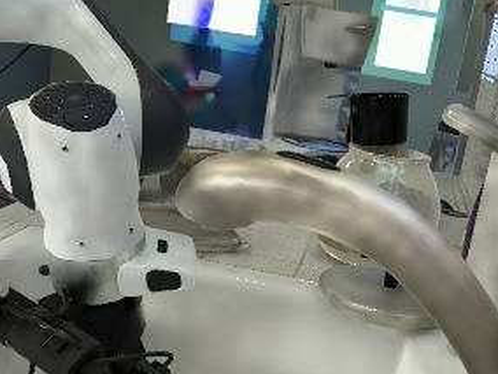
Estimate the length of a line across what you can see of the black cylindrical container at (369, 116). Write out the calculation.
Physical size: about 6.3 cm
Edge pixels: (369, 93), (369, 145)
Size in the image = 145 - 93 = 52 px
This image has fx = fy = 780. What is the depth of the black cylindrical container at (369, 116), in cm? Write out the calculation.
Depth = focal length * physical size / size in the image = 780 * 6.3 / 52 = 94.5 cm
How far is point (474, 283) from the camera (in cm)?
42.6
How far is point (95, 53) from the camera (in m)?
0.777
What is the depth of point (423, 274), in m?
0.423
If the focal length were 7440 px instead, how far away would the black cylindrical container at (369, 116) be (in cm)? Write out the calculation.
Depth = focal length * physical size / size in the image = 7440 * 6.3 / 52 = 901.4 cm
